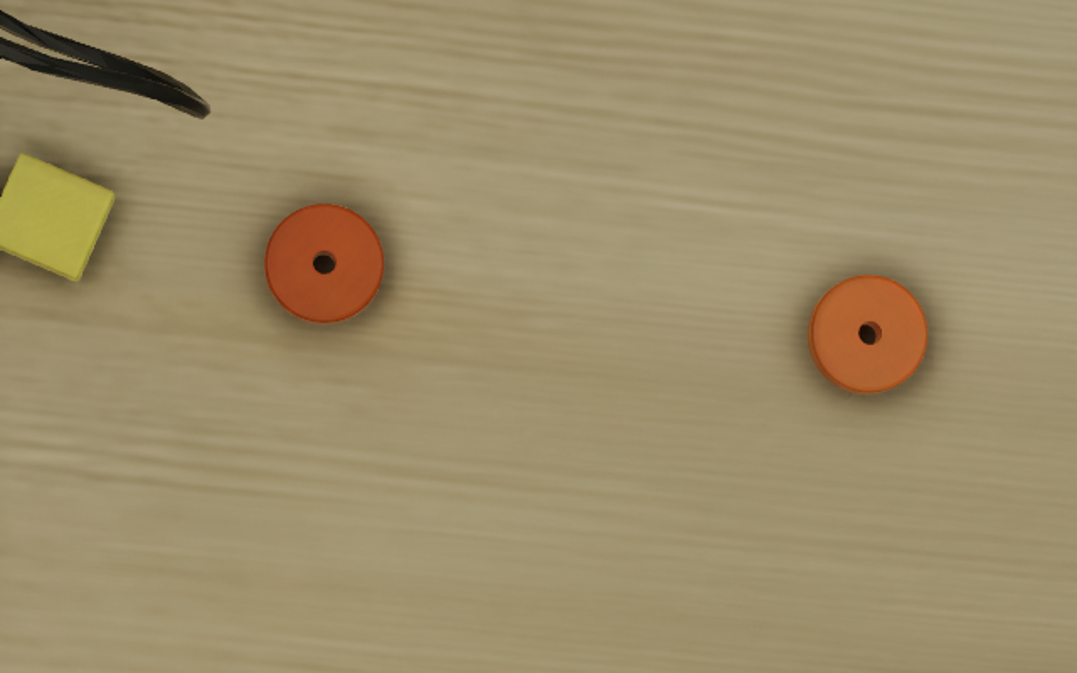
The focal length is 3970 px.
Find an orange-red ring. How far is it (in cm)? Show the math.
Position in the image: (332, 290)
Opposite edges: (323, 204), (323, 324)
Span in the image = 324 - 204 = 120 px
True span: about 3.7 cm
Depth = focal length * true span / span in the image = 3970 * 3.7 / 120 = 122.4 cm
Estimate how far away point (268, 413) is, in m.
1.227
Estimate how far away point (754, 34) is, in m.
1.253
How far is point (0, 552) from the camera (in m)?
1.216
